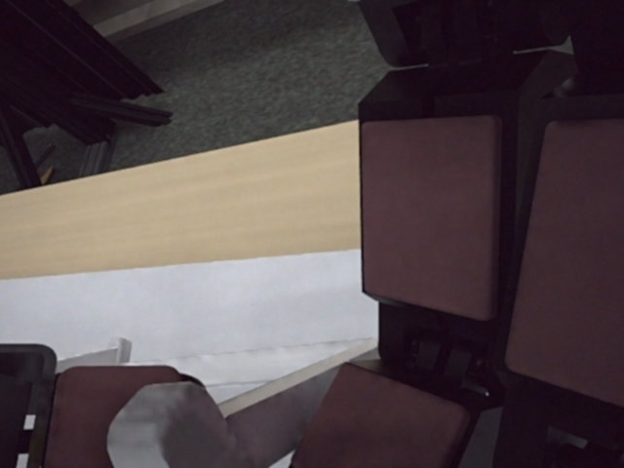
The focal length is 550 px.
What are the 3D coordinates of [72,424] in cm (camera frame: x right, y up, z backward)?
(-3.7, -3.0, -8.4)

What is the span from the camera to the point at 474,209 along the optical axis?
0.078 metres

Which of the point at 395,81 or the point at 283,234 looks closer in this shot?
the point at 395,81

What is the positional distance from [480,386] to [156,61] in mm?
1819

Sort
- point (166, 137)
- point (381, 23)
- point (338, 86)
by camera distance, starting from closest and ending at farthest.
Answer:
point (381, 23), point (338, 86), point (166, 137)

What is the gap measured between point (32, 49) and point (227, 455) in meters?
1.685

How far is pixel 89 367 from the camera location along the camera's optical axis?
3.66 inches

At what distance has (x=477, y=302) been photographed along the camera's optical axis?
0.263ft

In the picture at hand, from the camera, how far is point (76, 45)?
1.464m

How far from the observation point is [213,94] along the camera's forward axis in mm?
1534

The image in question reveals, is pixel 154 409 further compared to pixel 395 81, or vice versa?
pixel 395 81

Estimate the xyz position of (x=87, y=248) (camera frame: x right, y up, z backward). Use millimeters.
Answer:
(-191, -12, -460)

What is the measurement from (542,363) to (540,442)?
0.013 meters

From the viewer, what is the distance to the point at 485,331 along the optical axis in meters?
0.088

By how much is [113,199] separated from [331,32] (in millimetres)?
1072

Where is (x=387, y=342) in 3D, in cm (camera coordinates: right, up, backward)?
(1.4, -2.0, -10.3)

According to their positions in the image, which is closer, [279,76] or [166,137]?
[279,76]

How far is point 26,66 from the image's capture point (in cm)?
141.8

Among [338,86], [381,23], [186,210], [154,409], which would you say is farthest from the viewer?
[338,86]

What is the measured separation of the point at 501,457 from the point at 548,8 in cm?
6.0

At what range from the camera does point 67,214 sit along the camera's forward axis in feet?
1.618

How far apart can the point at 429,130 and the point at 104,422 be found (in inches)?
2.66

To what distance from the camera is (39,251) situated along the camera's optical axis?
49.2 cm
